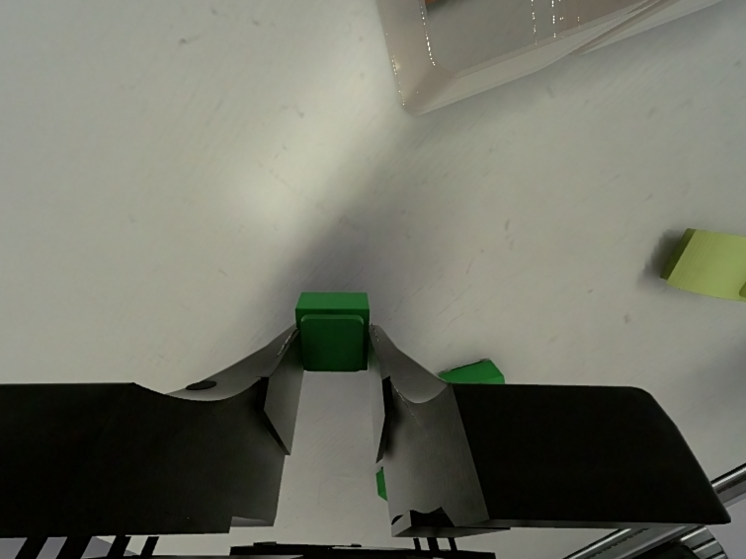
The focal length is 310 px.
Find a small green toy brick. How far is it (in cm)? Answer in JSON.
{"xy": [340, 325], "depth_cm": 12.7}
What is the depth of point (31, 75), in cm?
15.1
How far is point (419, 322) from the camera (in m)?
0.207
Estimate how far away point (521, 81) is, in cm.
15.5
